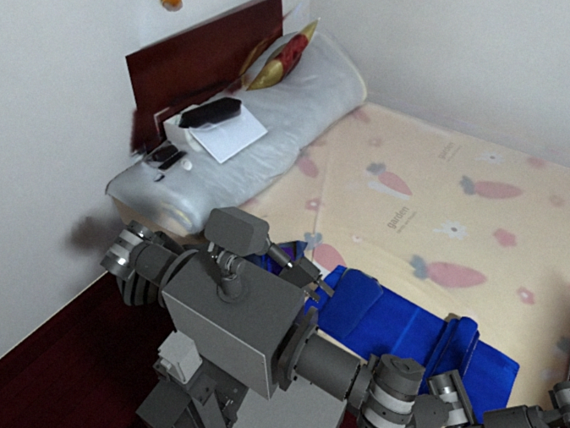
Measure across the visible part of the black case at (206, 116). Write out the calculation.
Physical size ≈ 36.2 cm
Edge pixels: (178, 127), (241, 103)
Apparent size = √((241 − 178)² + (127 − 103)²) = 67 px
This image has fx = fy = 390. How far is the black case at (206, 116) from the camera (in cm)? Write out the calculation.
Distance from the camera = focal length × physical size / apparent size = 390 × 36.2 / 67 = 210.7 cm
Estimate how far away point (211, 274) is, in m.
0.928
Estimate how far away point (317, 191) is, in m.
1.942
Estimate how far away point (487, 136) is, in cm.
264.4
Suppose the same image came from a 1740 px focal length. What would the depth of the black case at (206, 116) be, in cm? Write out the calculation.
Distance from the camera = focal length × physical size / apparent size = 1740 × 36.2 / 67 = 940.1 cm
